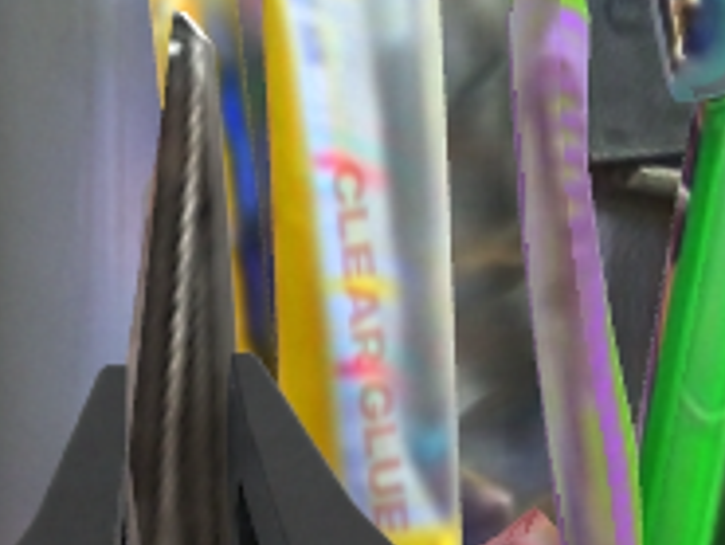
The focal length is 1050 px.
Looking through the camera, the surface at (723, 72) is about 8 inches away.
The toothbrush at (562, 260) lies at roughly 8 inches from the camera.
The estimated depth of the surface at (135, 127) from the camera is 8 inches.
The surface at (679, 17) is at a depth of 8 inches.
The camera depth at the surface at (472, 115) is 8 inches.
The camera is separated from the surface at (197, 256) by 5 inches.
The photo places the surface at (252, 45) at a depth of 8 inches.
